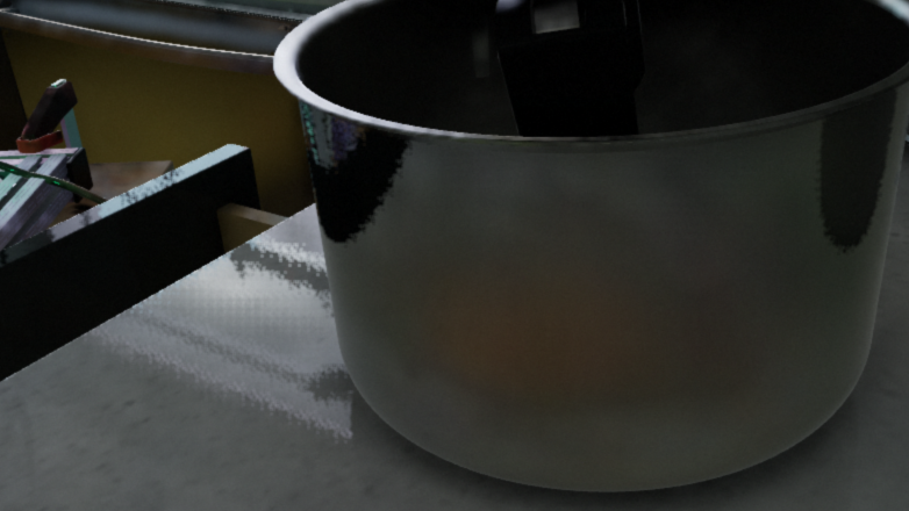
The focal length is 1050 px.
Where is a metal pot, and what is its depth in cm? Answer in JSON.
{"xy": [537, 267], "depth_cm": 23.1}
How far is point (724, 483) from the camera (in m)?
0.273
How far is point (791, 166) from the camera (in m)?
0.222
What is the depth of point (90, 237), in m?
0.561
